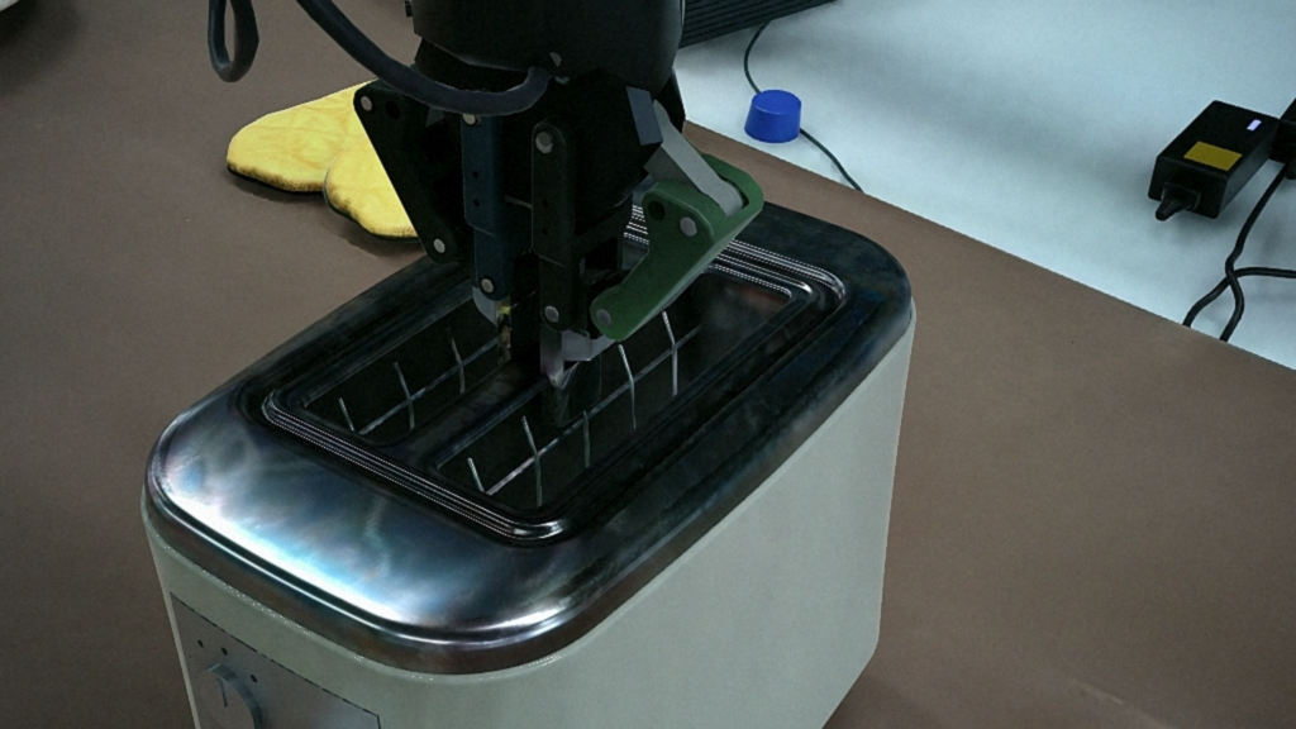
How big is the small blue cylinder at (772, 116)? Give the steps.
Physical size ≈ 3.7 cm
Edge pixels: (746, 116), (801, 116)
Apparent size = 801 - 746 = 55 px
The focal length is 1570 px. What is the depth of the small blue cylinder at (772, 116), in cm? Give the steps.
Distance from the camera = focal length × physical size / apparent size = 1570 × 3.7 / 55 = 105.6 cm
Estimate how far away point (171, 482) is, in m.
0.434
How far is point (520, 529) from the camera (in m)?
0.414
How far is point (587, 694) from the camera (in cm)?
41.0
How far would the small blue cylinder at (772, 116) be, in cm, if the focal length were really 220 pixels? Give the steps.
Distance from the camera = focal length × physical size / apparent size = 220 × 3.7 / 55 = 14.8 cm
